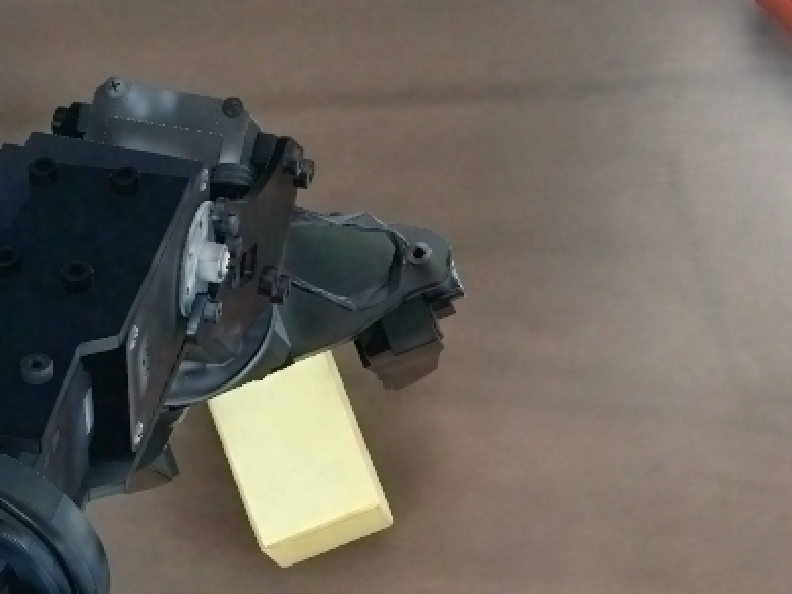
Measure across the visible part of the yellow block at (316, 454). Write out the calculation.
True size ≈ 3.0 cm
Opposite edges: (238, 484), (362, 438)
Size in pixels = √((362 − 238)² + (484 − 438)²) = 132 px
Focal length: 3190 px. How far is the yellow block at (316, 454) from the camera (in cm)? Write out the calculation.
Depth = focal length × true size ÷ size in pixels = 3190 × 3.0 ÷ 132 = 72.5 cm
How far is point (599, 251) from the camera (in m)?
0.745
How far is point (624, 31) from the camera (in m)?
0.757
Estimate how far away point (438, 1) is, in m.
0.761
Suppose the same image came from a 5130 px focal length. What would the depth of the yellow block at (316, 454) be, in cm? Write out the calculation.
Depth = focal length × true size ÷ size in pixels = 5130 × 3.0 ÷ 132 = 116.6 cm
